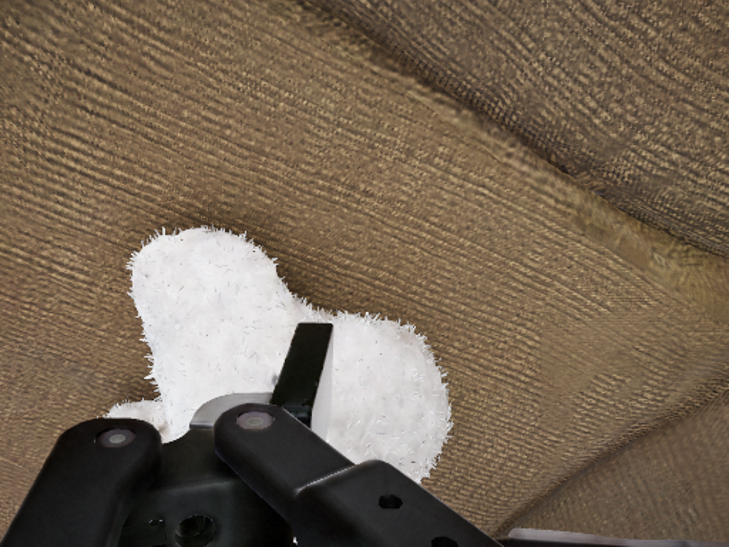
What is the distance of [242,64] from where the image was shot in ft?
0.787

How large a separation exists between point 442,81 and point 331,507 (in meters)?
0.197

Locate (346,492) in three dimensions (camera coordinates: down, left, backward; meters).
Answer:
(0.025, 0.002, -0.091)

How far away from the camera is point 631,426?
33.9 cm

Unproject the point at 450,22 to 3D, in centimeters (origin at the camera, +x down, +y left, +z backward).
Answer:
(-7.7, -2.6, -23.6)

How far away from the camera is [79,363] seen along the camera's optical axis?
0.308 meters

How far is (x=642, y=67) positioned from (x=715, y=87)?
0.024 meters

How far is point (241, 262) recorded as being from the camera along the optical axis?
0.798 feet

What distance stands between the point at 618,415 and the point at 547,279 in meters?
0.083

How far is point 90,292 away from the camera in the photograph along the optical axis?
0.282 metres

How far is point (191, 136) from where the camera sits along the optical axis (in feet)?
0.824

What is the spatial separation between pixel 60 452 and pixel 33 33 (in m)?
0.166

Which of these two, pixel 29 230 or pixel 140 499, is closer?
pixel 140 499

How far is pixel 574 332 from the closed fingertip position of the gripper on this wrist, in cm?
14.0

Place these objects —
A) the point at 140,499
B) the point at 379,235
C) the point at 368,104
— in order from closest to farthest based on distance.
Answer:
the point at 140,499
the point at 368,104
the point at 379,235

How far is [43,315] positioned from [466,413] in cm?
17.6

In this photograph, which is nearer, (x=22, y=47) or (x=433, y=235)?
(x=22, y=47)

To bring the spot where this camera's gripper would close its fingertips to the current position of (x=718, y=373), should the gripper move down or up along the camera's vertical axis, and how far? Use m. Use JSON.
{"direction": "down", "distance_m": 0.023}

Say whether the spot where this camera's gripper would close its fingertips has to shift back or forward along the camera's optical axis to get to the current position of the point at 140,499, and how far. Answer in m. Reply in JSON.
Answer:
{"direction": "back", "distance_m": 0.064}

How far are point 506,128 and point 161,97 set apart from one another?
11.7 centimetres

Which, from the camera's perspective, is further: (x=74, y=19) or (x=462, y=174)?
(x=462, y=174)

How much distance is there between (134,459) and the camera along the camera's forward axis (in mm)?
102

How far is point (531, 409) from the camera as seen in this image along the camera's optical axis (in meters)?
0.335

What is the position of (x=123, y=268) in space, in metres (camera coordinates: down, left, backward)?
(-0.002, 0.086, -0.276)

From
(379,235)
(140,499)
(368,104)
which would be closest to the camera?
(140,499)

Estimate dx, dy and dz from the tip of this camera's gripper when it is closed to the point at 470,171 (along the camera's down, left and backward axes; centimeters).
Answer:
(-5.2, 0.1, -9.5)

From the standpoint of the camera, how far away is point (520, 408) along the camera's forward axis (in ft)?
1.096
